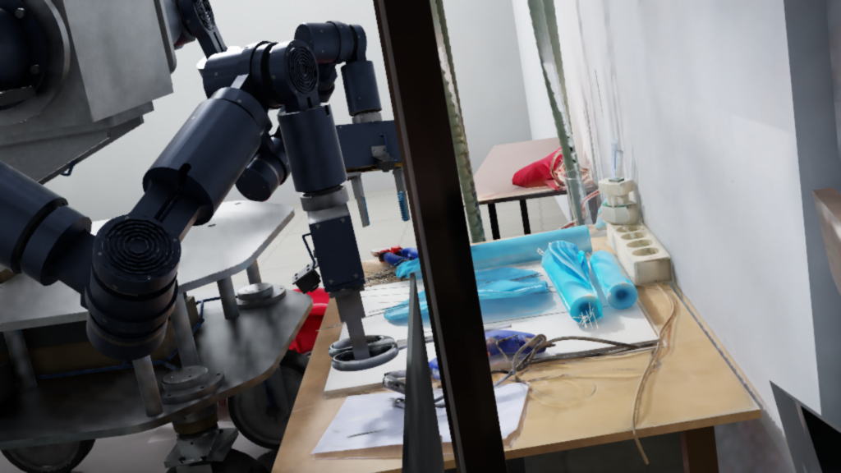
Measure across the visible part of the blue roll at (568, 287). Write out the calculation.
Real size ≈ 4.7 cm
Endpoints: (558, 294), (588, 277)
Apparent size = √((588 − 558)² + (294 − 277)²) = 34 px
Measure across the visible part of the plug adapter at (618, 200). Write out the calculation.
Real size ≈ 7.4 cm
Endpoints: (615, 176), (621, 224)
Apparent size = √((621 − 615)² + (224 − 176)²) = 48 px
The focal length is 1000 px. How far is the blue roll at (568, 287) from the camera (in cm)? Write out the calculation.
Depth = focal length × real size ÷ apparent size = 1000 × 4.7 ÷ 34 = 138.2 cm
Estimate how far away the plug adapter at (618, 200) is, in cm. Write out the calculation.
Depth = focal length × real size ÷ apparent size = 1000 × 7.4 ÷ 48 = 154.2 cm
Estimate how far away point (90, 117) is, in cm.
118.4
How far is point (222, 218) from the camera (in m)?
1.502
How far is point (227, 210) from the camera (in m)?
1.554
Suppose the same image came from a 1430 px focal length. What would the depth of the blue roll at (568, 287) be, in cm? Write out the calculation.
Depth = focal length × real size ÷ apparent size = 1430 × 4.7 ÷ 34 = 197.7 cm
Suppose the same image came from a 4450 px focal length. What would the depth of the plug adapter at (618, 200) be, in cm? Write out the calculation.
Depth = focal length × real size ÷ apparent size = 4450 × 7.4 ÷ 48 = 686.0 cm
